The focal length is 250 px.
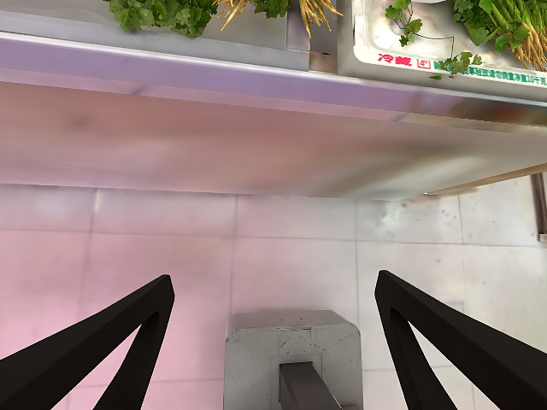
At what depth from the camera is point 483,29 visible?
390 millimetres

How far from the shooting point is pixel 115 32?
315 mm

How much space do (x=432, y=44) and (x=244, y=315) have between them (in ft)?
3.33

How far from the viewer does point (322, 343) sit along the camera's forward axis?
3.016ft

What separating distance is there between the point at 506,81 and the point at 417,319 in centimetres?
46.2

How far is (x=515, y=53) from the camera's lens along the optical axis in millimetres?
399

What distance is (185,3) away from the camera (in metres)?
0.32

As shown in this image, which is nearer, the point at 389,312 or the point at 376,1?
the point at 389,312

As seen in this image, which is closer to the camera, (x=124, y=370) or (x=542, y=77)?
(x=124, y=370)

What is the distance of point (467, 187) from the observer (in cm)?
118.4

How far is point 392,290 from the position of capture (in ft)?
0.31

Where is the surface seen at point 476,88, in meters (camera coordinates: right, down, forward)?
(0.306, -0.176, 0.381)

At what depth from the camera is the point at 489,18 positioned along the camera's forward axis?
38.5 cm

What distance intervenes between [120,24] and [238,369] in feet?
3.14

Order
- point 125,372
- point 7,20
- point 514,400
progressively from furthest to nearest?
1. point 7,20
2. point 125,372
3. point 514,400

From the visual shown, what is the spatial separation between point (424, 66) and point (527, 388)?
40.3cm

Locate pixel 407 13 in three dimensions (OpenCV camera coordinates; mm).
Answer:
(206, -296, 390)
